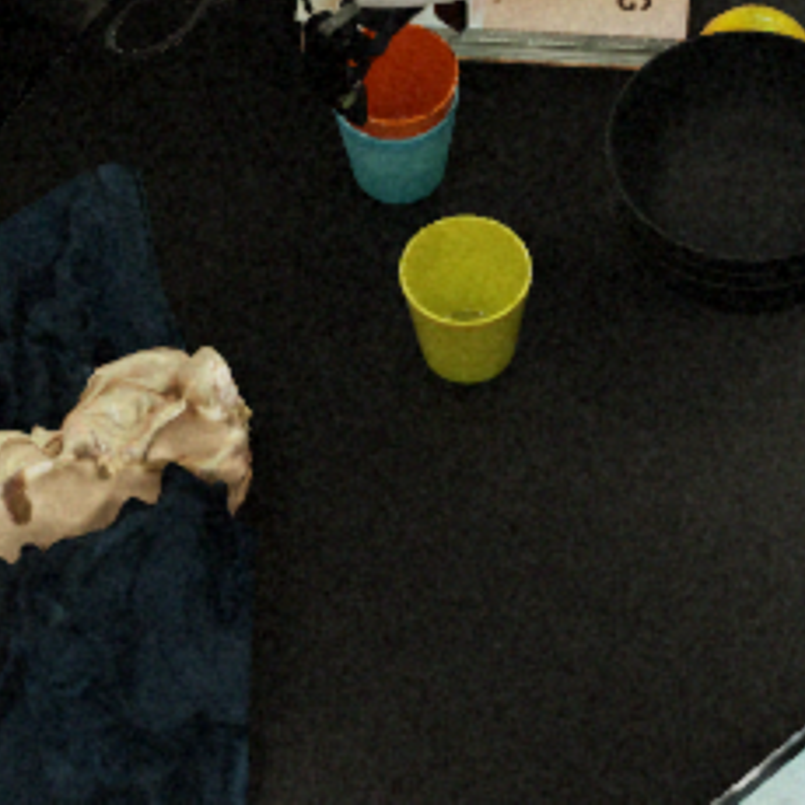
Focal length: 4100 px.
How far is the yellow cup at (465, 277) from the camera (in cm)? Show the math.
Actual size: about 9.9 cm
Endpoints: (465, 217), (465, 381)
Size in the image = 381 - 217 = 164 px
Depth = focal length * actual size / size in the image = 4100 * 9.9 / 164 = 247.5 cm
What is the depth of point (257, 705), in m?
2.348
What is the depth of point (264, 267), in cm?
252.8
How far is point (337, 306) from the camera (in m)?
2.508
